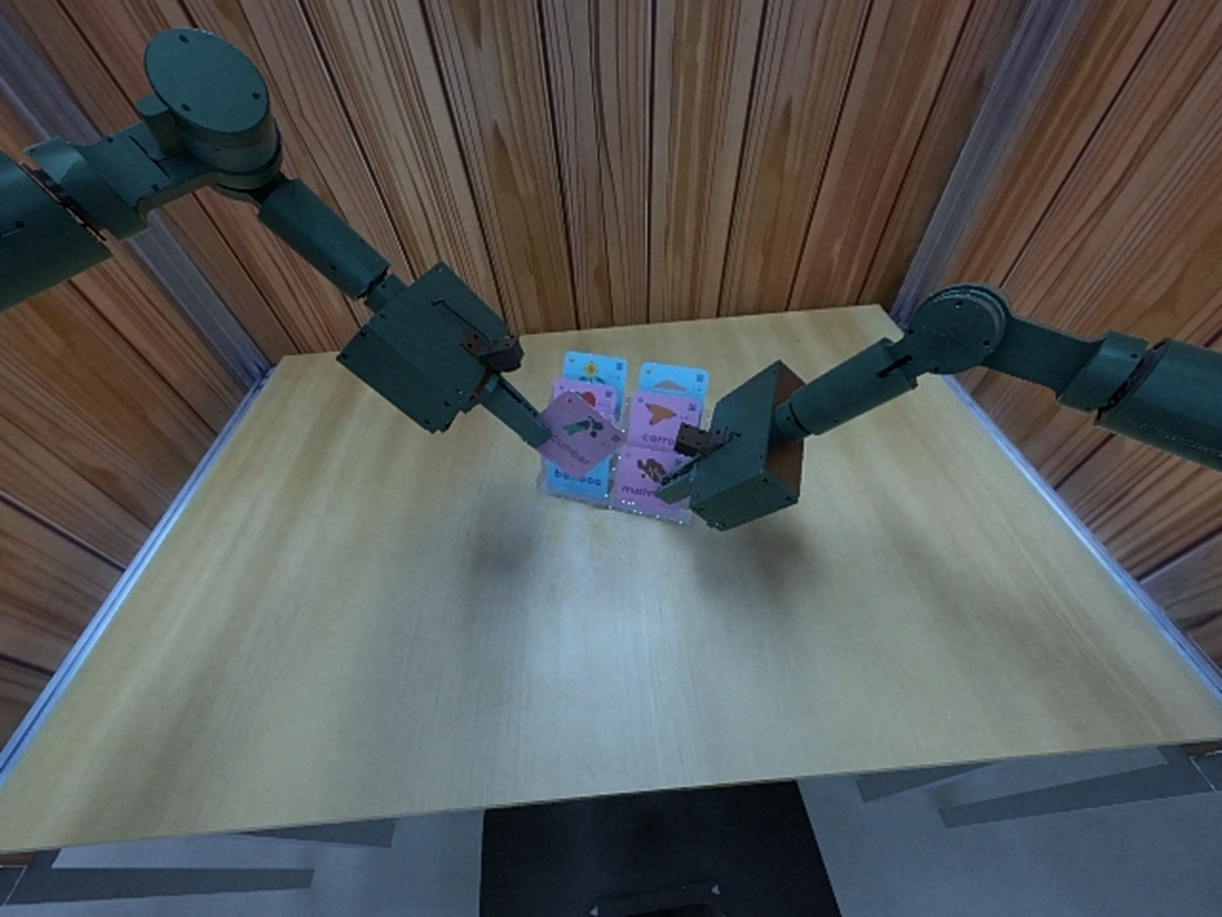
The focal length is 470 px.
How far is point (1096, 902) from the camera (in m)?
0.85
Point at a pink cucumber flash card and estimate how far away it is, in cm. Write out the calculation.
Location: (569, 438)
Edges: (542, 410), (601, 460)
Size in pixels = √((601 - 542)² + (460 - 410)²) = 77 px
Actual size ≈ 7.8 cm
Depth = focal length · actual size / size in pixels = 470 · 7.8 / 77 = 47.6 cm
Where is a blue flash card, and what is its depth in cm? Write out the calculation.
Location: (678, 379)
Edges: (638, 388), (704, 399)
Size in pixels = √((704 - 638)² + (399 - 388)²) = 67 px
Actual size ≈ 8.0 cm
Depth = focal length · actual size / size in pixels = 470 · 8.0 / 67 = 56.1 cm
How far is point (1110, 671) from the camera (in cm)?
43.5
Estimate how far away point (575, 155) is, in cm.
63.9
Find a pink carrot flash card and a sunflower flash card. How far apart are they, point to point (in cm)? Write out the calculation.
Pink carrot flash card: at (657, 430), depth ≈ 55.7 cm
Sunflower flash card: at (596, 373), depth ≈ 57.3 cm
Gap across the image ≈ 10.3 cm
Depth gap = 57.3 - 55.7 = 1.6 cm
Distance = √(gap across the image² + depth gap²) = √(10.3² + 1.6²) = 10.4 cm
